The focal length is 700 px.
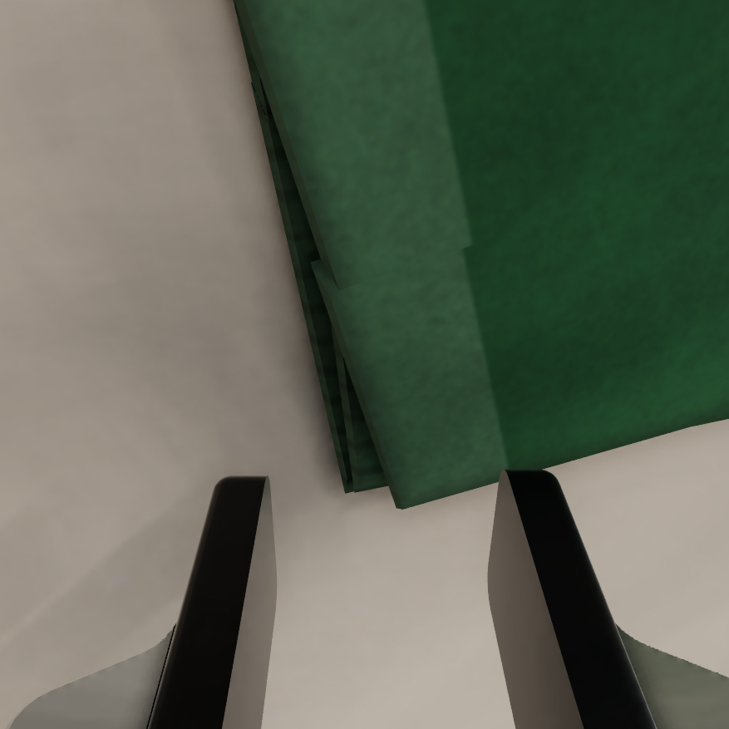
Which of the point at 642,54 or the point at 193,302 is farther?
the point at 193,302

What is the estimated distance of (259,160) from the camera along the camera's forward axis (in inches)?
4.53

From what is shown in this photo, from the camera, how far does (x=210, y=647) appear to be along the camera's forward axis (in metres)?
0.062

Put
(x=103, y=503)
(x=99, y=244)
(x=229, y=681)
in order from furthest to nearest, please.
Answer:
1. (x=103, y=503)
2. (x=99, y=244)
3. (x=229, y=681)

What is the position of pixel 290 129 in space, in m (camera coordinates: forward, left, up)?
(0.100, 0.011, 0.034)

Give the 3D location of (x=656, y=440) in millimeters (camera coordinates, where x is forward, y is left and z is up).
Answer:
(166, -69, -18)

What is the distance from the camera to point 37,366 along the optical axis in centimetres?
12.7

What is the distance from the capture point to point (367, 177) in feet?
0.348

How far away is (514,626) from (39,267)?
0.094 metres

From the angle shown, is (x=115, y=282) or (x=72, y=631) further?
(x=72, y=631)

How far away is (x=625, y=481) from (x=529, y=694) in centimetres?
11.0

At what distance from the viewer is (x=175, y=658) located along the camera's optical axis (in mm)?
61

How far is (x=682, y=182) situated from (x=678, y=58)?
2.0 cm

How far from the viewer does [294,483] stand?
153 millimetres

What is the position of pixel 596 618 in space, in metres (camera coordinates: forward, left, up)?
(0.064, -0.021, -0.023)

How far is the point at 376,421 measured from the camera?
5.15 inches

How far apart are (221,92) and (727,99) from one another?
3.11 inches

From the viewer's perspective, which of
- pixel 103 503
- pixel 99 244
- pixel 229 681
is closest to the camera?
pixel 229 681

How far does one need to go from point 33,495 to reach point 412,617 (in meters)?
0.098

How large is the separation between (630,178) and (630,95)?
1.3 centimetres

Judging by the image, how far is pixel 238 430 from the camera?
0.143 metres

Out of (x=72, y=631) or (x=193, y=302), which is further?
(x=72, y=631)

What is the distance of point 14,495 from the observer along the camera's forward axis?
14.1 cm
